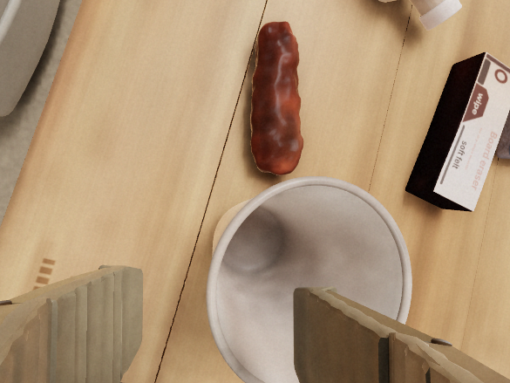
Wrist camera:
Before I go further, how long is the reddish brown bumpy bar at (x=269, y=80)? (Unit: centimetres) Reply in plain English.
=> Judging from the image, the reddish brown bumpy bar at (x=269, y=80) is about 13.1cm long.
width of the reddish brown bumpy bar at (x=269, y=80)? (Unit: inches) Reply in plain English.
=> A gripper closing on the reddish brown bumpy bar at (x=269, y=80) needs an opening of about 1.7in.
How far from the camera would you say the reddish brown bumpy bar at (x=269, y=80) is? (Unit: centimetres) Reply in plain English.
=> The reddish brown bumpy bar at (x=269, y=80) appears at a camera distance of 22.2cm.
